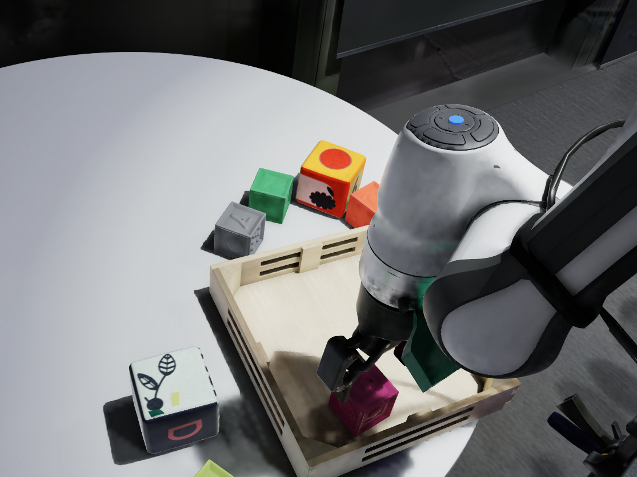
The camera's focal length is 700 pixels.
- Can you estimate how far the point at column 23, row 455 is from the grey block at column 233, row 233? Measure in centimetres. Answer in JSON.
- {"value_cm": 37.7}
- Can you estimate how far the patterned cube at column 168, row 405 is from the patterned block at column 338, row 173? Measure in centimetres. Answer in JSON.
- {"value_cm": 44.6}
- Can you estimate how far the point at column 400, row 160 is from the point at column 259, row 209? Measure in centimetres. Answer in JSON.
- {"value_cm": 51.1}
